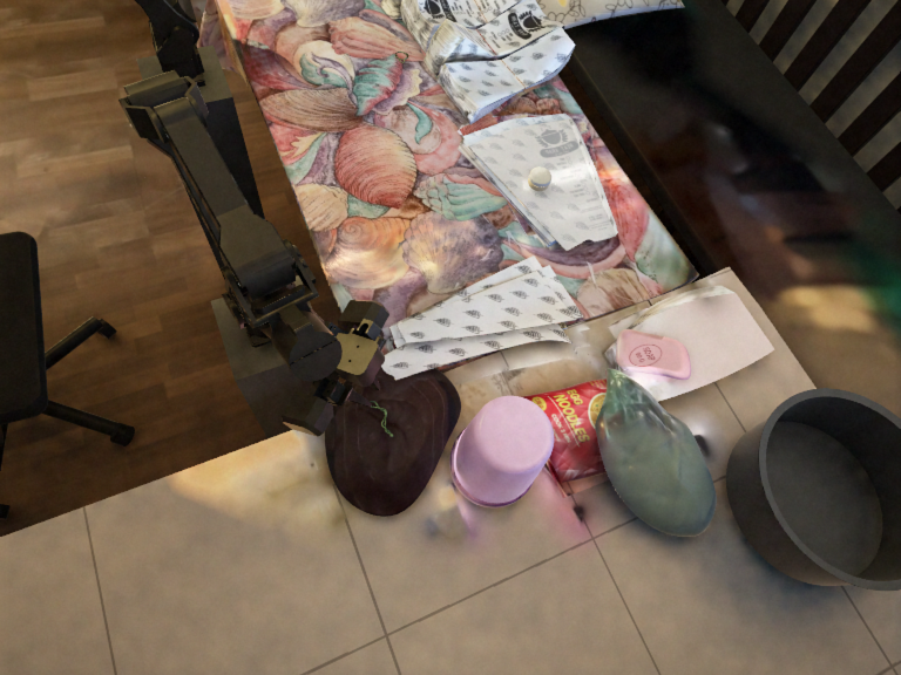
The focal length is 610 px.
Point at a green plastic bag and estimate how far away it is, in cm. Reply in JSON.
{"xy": [629, 444], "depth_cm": 82.4}
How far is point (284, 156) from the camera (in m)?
1.064
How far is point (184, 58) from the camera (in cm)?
103.8
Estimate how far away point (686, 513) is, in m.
0.802
